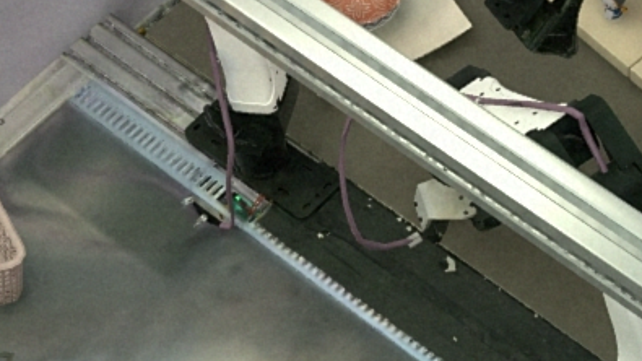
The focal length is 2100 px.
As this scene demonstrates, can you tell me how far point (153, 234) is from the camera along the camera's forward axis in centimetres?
245.1

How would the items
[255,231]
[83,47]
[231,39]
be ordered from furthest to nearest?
[83,47]
[255,231]
[231,39]

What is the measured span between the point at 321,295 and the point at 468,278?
0.168 meters

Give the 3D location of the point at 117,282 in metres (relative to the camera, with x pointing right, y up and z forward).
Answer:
(-0.233, -0.116, 2.422)

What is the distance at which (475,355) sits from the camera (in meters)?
2.306

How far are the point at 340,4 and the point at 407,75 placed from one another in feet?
4.258

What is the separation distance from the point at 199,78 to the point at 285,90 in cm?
25.2

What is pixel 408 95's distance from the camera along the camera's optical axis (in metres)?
1.298

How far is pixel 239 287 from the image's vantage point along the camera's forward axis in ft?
7.865

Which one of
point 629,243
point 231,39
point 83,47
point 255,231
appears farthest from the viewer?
point 83,47

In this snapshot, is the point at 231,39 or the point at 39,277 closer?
the point at 231,39

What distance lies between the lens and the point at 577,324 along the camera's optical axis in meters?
2.319

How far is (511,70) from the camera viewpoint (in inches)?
99.10

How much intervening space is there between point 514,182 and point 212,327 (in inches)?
46.05

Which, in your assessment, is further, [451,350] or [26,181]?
[26,181]

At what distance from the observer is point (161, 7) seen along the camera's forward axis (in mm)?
2716

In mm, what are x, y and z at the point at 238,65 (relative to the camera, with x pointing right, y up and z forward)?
(-90, 124, 2282)

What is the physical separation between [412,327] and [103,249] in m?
0.381

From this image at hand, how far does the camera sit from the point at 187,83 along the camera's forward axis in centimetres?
258.2

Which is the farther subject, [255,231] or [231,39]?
[255,231]

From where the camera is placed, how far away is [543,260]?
7.771ft

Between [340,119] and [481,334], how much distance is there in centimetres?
34.2

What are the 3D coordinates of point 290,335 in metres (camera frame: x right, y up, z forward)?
(-0.034, -0.174, 2.354)
